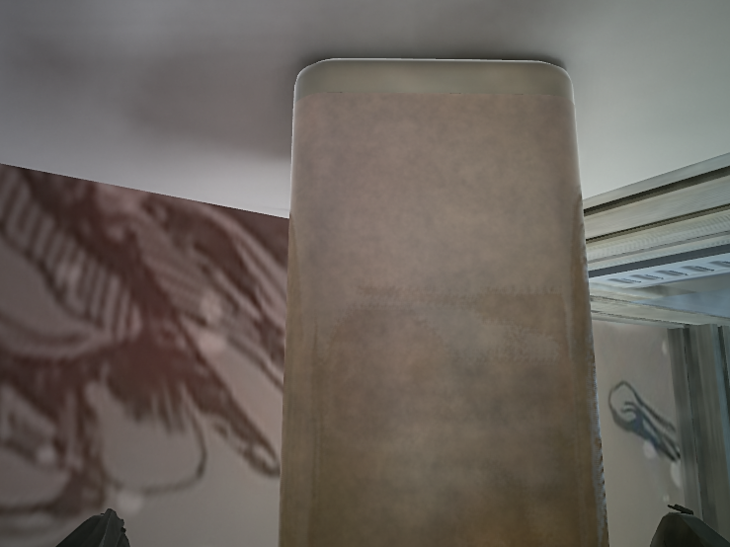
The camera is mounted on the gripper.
Query: Give the depth of the spot at pixel 226,377 relative to the camera.
Result: I'd estimate 22.6 cm.
Query: I'm trying to tell which is farther from the camera, the spot at pixel 444,14 or the spot at pixel 663,368.
Result: The spot at pixel 663,368, by depth.
Query: What's the extra depth of the spot at pixel 670,475 beyond the spot at pixel 541,3?
Result: Something like 30.7 cm.
Query: What is the distance between the spot at pixel 541,3 and the spot at pixel 444,14, measured point to point?
Result: Estimated: 1.4 cm.
Query: need distance the spot at pixel 663,368 to the spot at pixel 670,475
Result: Looks like 7.3 cm.
